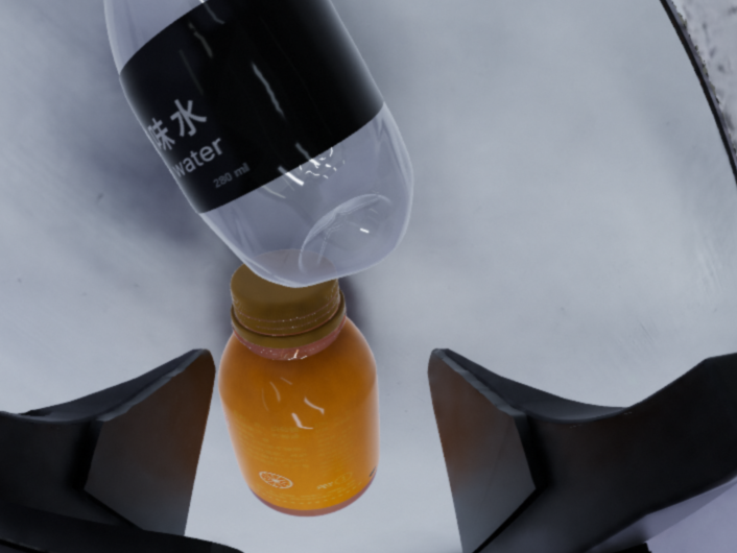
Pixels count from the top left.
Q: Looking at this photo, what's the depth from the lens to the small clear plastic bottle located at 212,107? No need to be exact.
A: Approximately 0.09 metres
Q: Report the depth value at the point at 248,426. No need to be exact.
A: Approximately 0.16 metres
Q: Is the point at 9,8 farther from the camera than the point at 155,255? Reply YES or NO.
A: NO
